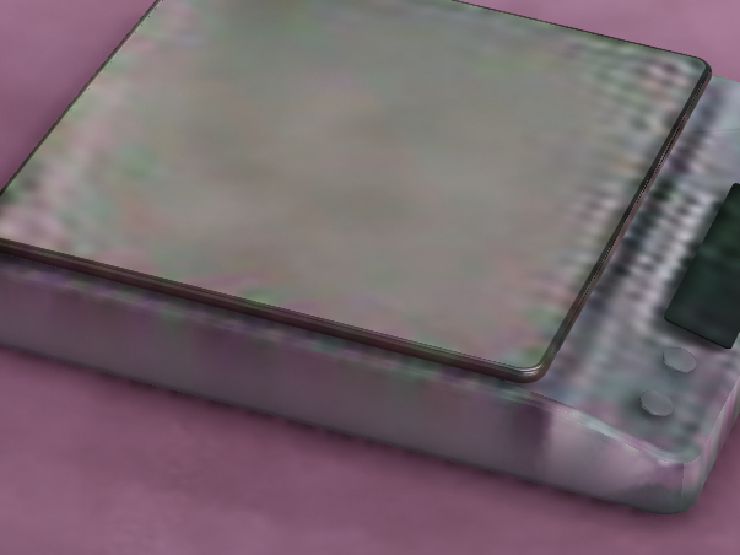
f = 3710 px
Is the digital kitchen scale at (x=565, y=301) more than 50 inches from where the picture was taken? no
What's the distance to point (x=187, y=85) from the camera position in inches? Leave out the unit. 24.6
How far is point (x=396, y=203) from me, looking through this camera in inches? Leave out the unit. 23.6
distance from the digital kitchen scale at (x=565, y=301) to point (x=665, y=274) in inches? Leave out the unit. 1.0
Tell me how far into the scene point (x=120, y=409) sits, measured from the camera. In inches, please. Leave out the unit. 23.0
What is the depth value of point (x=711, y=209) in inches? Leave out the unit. 24.2
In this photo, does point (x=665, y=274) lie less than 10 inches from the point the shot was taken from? no
